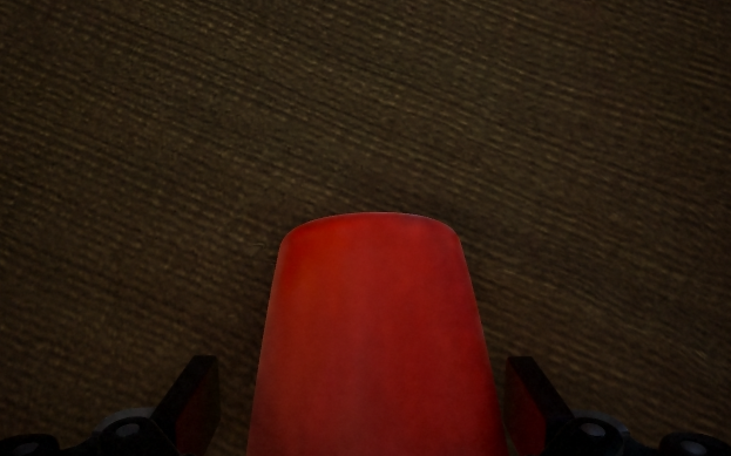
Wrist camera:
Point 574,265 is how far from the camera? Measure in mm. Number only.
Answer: 200
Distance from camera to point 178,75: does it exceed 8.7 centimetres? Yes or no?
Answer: yes
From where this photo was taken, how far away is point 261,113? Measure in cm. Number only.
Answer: 21
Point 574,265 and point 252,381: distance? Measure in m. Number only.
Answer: 0.12
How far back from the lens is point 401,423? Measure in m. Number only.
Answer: 0.12
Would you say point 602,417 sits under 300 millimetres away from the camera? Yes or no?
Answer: yes
